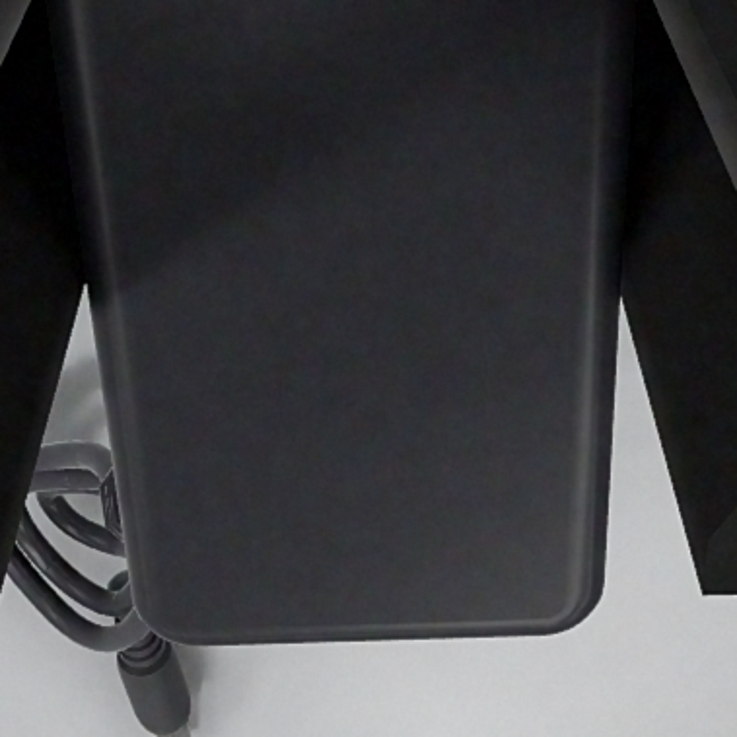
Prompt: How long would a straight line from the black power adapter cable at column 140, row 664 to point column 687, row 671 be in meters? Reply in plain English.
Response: Estimated: 0.090 m.

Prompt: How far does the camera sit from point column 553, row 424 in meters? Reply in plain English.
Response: 0.090 m or so.

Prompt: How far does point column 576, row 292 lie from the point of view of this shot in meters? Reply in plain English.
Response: Depth: 0.085 m.

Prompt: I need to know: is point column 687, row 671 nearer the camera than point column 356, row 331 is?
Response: no

